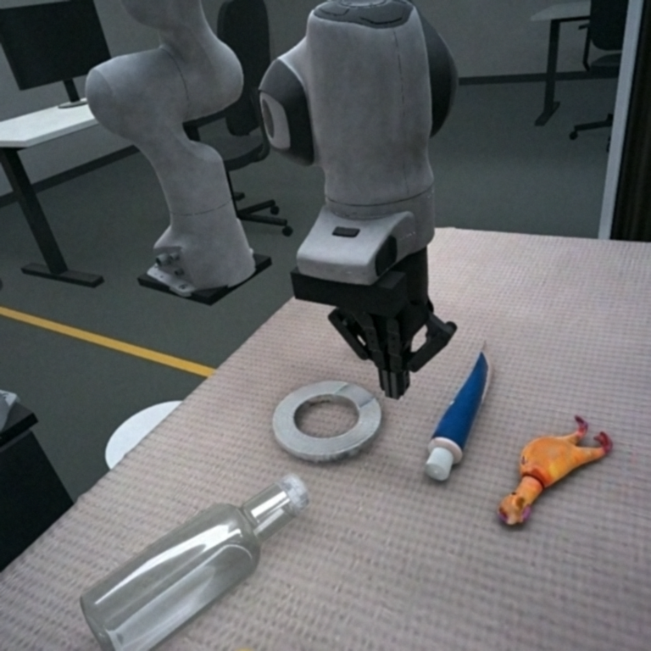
What's the distance to the spot at pixel <296, 640> from the camera position? Use centimetres.
44.0 cm.
Let me know the depth of the spot at pixel <208, 213>. Use centimetres.
91.2 cm.
If I drew a straight line from the translucent bottle located at <232, 553> to the light grey tape roll located at <371, 415>, how long would it be? Use centimetres.
23.6 cm.
Is the orange rubber chicken toy located at <545, 470> more remote from the camera than the light grey tape roll located at <371, 415>?
No.
